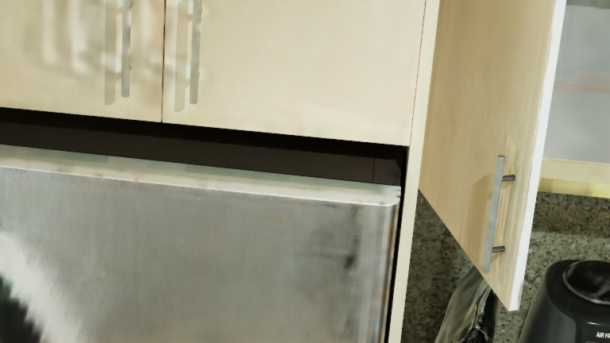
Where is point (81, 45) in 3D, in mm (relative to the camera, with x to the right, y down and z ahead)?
(-325, -183, 2596)

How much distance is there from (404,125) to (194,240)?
0.35 meters

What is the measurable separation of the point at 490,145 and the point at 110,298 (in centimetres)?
63.3

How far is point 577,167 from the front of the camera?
3.08 m

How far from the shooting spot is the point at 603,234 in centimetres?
346.3

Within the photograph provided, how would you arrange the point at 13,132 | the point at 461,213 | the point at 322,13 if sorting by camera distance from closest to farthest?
the point at 322,13
the point at 13,132
the point at 461,213

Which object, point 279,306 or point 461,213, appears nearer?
point 279,306

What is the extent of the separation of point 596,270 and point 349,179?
887 millimetres

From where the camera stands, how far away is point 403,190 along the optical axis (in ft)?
9.04

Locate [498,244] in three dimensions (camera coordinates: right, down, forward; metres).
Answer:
(0.302, 0.113, 2.786)

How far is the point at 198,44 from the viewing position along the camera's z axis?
254.2 centimetres

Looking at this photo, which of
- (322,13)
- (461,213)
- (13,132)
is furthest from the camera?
(461,213)

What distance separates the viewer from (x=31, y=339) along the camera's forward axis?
276.1 centimetres

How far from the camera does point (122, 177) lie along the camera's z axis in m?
2.61

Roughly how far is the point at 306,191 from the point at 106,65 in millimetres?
346

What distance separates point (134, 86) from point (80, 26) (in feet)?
0.39

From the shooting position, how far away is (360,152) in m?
2.73

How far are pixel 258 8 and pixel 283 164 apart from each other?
263mm

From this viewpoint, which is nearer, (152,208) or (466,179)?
(152,208)

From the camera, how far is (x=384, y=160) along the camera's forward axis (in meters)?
2.71

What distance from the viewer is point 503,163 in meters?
2.68

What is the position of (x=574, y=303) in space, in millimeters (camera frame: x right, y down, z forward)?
(498, 244, 3297)

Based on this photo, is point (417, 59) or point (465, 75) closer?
point (417, 59)
